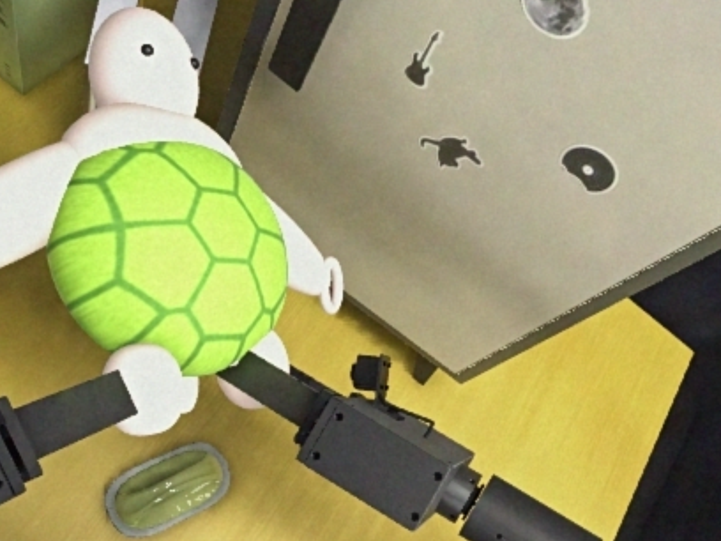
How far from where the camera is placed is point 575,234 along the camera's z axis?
2.214ft

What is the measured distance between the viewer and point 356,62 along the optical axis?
2.207ft

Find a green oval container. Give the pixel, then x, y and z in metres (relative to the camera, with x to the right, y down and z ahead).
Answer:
(159, 504), at (-0.228, 0.271, 0.939)

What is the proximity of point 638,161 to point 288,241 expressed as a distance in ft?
0.869

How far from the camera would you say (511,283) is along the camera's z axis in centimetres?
78.2

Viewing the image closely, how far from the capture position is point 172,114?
55.7cm

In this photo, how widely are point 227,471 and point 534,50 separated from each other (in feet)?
2.124

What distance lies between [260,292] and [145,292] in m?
0.076

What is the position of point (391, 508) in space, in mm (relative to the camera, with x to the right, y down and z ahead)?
(18, 138, 455)

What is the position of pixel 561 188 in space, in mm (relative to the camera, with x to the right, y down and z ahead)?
(164, -67, 644)

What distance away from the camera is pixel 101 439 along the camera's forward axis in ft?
3.197

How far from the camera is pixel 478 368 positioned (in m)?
0.956

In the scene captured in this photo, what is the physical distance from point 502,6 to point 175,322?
298mm

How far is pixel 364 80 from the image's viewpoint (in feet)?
2.239

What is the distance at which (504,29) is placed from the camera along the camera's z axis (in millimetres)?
561
